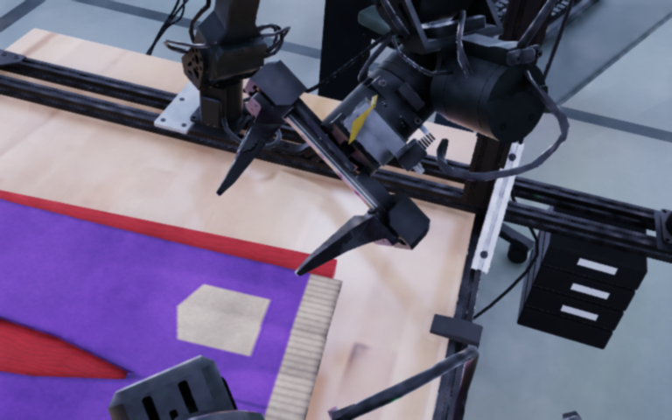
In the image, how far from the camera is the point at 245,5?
31.65 inches

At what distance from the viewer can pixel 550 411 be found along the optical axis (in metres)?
1.681

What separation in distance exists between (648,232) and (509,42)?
6.302 ft

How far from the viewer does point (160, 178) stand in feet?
2.966

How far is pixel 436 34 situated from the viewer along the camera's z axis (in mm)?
506

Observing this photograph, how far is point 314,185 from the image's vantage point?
923 mm

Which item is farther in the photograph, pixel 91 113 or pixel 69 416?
pixel 91 113

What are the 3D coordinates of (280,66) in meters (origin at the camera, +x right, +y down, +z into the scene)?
(-0.040, -0.105, 0.520)

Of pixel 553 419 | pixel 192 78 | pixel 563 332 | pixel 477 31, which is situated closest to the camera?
pixel 477 31

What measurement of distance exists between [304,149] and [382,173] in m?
0.107

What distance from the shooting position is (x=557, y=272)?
2.976ft

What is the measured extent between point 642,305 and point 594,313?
1.160 metres

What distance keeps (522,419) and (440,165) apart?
1346 mm

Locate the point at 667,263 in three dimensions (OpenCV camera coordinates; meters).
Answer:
(0.975, 0.158, 2.102)

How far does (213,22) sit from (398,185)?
11.94 inches

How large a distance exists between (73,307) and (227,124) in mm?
357

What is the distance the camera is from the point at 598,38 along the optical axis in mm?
1200

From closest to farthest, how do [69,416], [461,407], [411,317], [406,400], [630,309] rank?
1. [461,407]
2. [69,416]
3. [406,400]
4. [411,317]
5. [630,309]

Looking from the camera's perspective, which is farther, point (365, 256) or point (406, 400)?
point (365, 256)

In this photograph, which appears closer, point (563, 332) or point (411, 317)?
point (411, 317)

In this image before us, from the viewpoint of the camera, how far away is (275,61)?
1.707ft

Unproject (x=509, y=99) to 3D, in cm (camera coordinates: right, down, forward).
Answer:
(11.8, -7.5, 48.4)

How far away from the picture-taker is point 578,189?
91.67 inches
